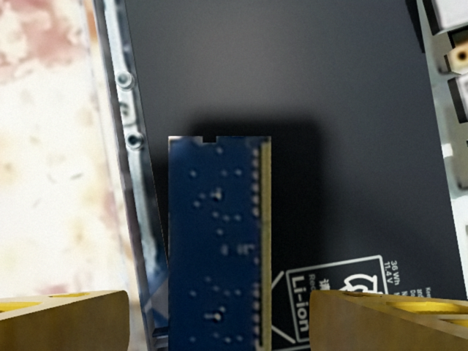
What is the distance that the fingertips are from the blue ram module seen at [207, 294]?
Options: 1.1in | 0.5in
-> 0.5in
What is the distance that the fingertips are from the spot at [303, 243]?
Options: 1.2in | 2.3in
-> 1.2in
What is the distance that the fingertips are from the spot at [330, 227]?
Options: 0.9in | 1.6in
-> 1.6in
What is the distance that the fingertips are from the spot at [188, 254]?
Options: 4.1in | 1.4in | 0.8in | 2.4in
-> 0.8in
